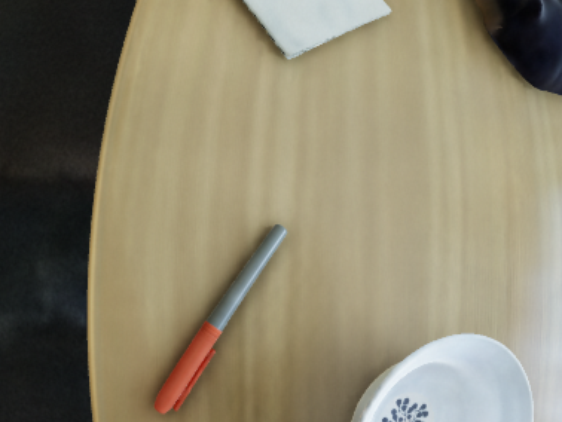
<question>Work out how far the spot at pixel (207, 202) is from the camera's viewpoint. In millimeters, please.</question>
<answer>approx. 253 mm</answer>
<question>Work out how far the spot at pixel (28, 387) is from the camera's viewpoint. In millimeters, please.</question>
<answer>approx. 798 mm</answer>
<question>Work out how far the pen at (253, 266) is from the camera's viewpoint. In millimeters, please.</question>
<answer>approx. 243 mm</answer>
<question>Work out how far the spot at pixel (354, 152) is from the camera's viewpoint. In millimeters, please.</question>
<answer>approx. 285 mm</answer>
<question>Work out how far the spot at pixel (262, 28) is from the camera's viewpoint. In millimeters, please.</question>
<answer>approx. 285 mm</answer>
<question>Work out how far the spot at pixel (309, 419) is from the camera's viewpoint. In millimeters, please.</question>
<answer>approx. 243 mm</answer>
